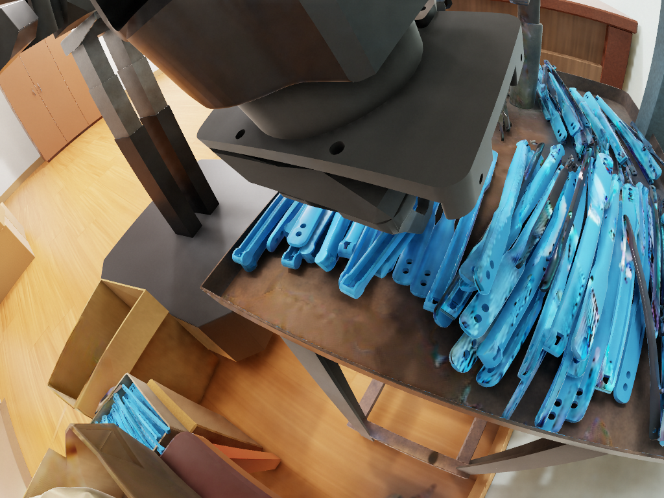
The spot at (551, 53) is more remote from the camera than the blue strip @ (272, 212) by 0.182 meters.
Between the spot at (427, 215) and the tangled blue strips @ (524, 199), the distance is 0.057 meters.
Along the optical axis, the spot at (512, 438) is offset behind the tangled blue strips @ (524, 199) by 0.340 meters.
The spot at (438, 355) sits 0.130 meters from the camera.
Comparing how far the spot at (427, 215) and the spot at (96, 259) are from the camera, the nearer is the spot at (427, 215).
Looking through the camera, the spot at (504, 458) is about 0.249 meters away.
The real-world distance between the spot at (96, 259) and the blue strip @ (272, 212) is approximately 1.628 meters.
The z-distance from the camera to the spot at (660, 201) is 0.138 meters.
